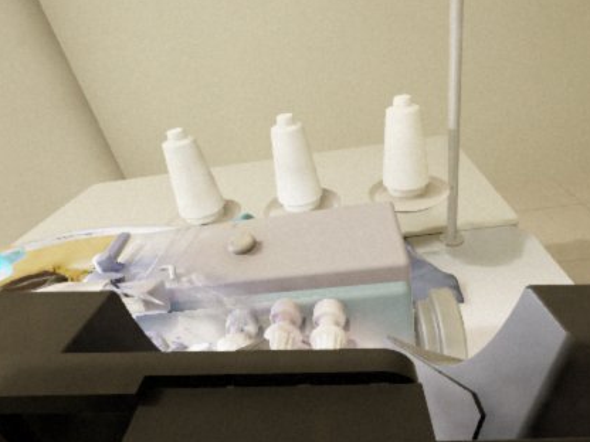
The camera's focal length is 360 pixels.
From the lens, the point at x=195, y=224 is about 561 millimetres away.
Weighing the point at x=273, y=339 against the point at x=404, y=111 for camera distance, the nearer is the point at x=273, y=339.
Of the point at x=104, y=327 and the point at x=291, y=278, the shallower in depth is the point at x=104, y=327.
In the real scene, the point at x=318, y=20 and the point at x=273, y=339 are separated by 1935 millimetres, point to point.
The segment joining the point at x=195, y=224 and the point at x=244, y=333 has a length of 336 millimetres.
